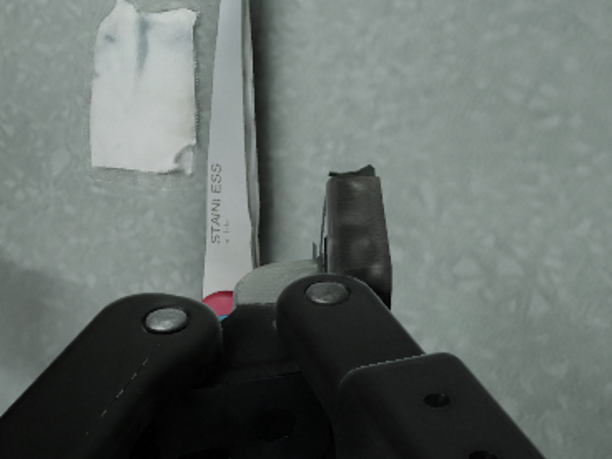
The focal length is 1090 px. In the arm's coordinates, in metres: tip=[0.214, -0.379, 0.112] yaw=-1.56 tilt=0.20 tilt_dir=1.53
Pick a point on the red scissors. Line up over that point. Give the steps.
Red scissors: at (227, 128)
Where the gripper would land: (534, 109)
Gap right in the image: about -0.065 m
Gap up in the image: about -0.006 m
Image right, in the arm's axes = (cos(yaw), sin(yaw)) = (cos(-1.56), sin(-1.56)) = (0.011, -1.000)
Image up, in the arm's axes = (-sin(yaw), cos(yaw)) = (1.000, 0.011)
Move = gap right * image right + gap up * image up = -0.065 * (0.011, -1.000) + (-0.006) * (1.000, 0.011) = (-0.007, 0.065) m
Goal = tip + move = (0.214, -0.379) + (-0.007, 0.065) = (0.207, -0.314) m
Length of the move = sqrt((-0.007)^2 + 0.065^2) = 0.065 m
Already lined up (within 0.02 m)? 0.065 >= 0.02, so no
